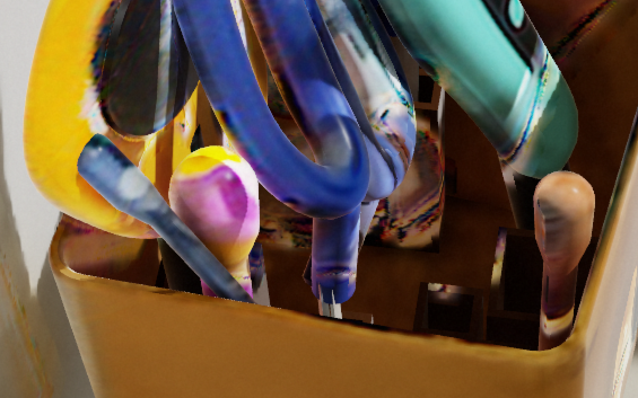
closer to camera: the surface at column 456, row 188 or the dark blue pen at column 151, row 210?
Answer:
The dark blue pen at column 151, row 210.
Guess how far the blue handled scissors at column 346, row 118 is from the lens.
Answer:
Roughly 17.5 in.
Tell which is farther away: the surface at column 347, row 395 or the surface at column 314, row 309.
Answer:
Looks like the surface at column 314, row 309.
